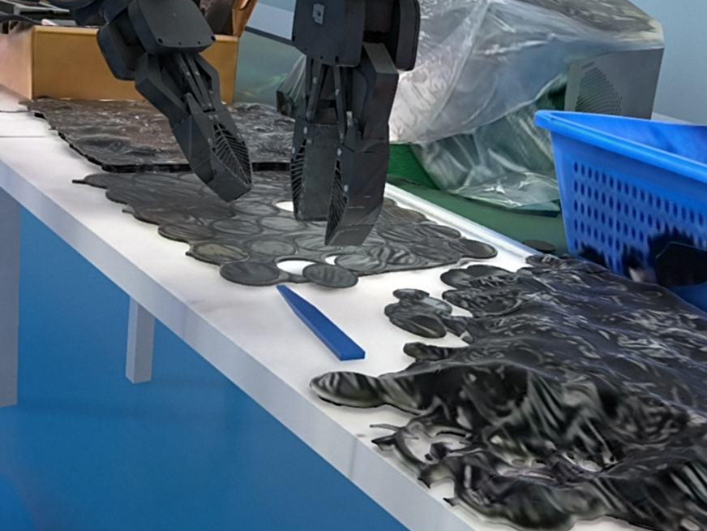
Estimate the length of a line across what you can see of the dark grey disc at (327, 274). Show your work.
Physical size ≈ 3.9 cm
Endpoints: (302, 270), (358, 281)
Apparent size = sqrt((358 - 302)^2 + (281 - 270)^2) = 57 px
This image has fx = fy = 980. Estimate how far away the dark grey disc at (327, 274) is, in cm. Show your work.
Depth = focal length * physical size / apparent size = 980 * 3.9 / 57 = 67.1 cm
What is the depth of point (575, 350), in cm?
57.5
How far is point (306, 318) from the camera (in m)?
0.601
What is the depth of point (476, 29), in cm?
96.0
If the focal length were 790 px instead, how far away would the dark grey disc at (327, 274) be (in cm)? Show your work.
Depth = focal length * physical size / apparent size = 790 * 3.9 / 57 = 54.1 cm
